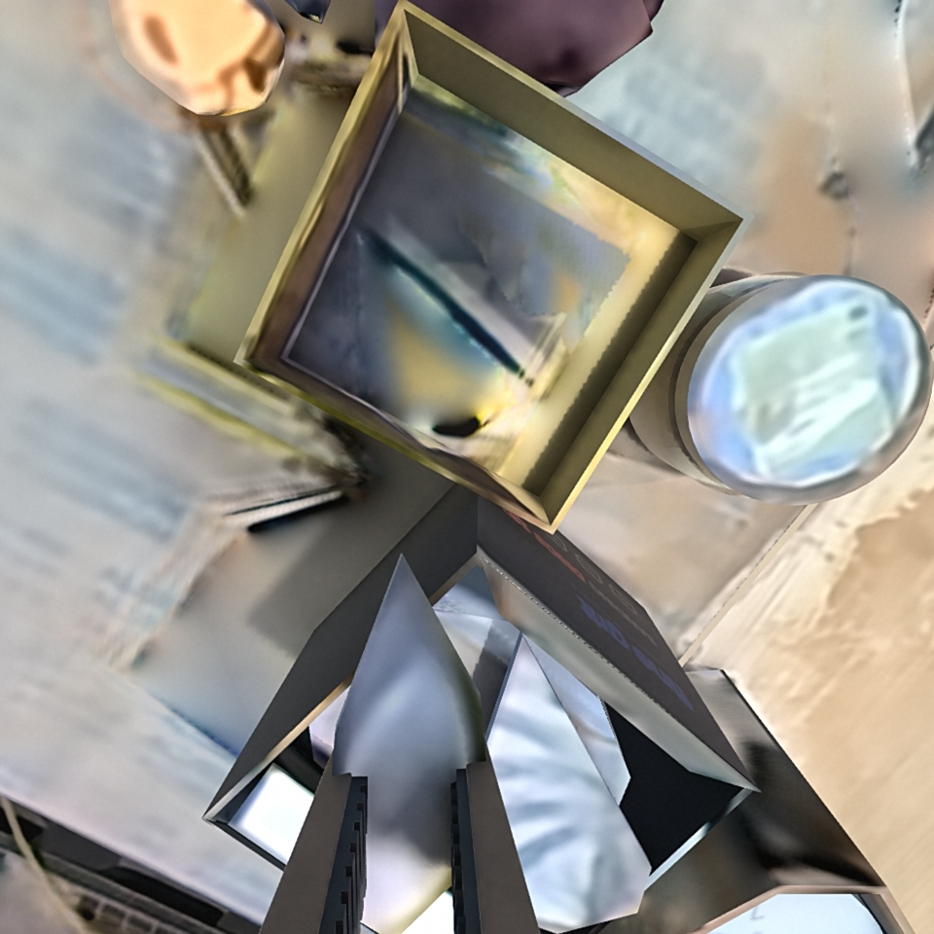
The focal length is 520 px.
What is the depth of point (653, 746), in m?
0.202
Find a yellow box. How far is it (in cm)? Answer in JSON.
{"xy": [451, 243], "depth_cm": 21.7}
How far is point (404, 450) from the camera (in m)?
0.194
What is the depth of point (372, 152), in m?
0.202
